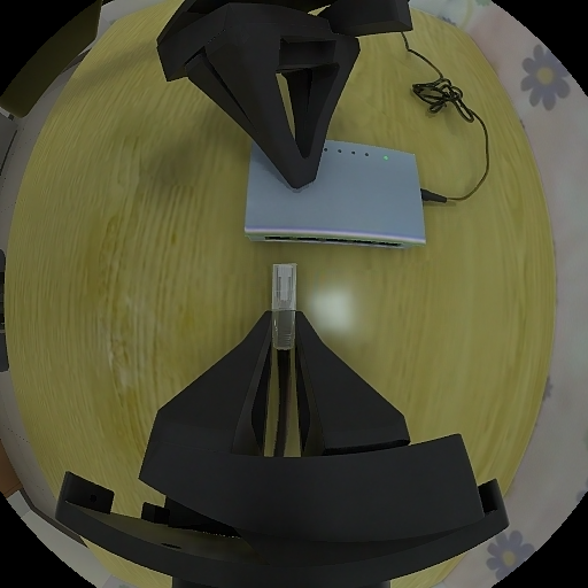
the black network cable seen at (278, 440) depth from viewpoint:
0.121 m
the spot at pixel (264, 368) z distance from camera:
0.101 m
distance the black network cable seen at (278, 440) to the spot at pixel (261, 117):
0.156 m
